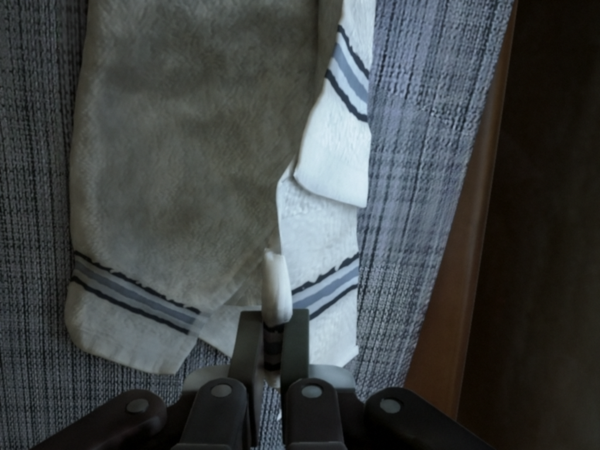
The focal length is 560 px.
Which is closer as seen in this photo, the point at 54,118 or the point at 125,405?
the point at 125,405

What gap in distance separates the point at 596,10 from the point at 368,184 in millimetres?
174

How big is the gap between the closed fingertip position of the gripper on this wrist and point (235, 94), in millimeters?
109

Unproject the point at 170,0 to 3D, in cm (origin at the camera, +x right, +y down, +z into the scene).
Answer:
(-5.0, -8.6, 21.5)

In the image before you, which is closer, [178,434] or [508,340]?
[178,434]

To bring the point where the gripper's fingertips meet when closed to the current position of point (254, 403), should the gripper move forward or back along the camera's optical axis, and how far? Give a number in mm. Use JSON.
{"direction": "back", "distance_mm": 35}

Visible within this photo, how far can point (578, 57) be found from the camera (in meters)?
0.333

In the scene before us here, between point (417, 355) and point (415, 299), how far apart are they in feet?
0.140

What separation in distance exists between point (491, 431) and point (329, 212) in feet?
1.237

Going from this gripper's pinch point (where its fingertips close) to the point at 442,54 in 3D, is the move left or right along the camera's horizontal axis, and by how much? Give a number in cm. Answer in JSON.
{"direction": "right", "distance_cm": 6.8}

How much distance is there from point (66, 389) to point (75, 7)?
19.9cm

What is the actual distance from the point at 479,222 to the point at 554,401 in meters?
0.172

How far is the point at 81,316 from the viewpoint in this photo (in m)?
0.277

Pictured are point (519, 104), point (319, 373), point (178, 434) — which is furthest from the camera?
point (519, 104)

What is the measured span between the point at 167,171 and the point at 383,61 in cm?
10.5

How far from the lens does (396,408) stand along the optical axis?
0.125 meters

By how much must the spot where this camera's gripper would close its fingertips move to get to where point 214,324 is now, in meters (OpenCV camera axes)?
(-0.036, 0.015, 0.111)

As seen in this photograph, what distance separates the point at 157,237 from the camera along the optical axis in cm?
26.2

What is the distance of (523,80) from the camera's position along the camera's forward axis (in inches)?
15.83

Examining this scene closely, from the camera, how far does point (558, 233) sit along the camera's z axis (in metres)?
0.363

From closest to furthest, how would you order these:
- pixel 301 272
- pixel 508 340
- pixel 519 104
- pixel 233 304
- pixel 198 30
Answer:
pixel 301 272 < pixel 198 30 < pixel 233 304 < pixel 519 104 < pixel 508 340

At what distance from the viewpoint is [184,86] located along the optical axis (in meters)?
0.233

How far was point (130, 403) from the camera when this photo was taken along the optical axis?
12.7 cm

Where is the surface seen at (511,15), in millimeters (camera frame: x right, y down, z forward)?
(90, -89, 240)

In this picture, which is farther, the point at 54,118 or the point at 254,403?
the point at 54,118

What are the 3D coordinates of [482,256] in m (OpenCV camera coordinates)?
(0.158, 0.027, 0.488)

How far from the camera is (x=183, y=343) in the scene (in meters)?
0.290
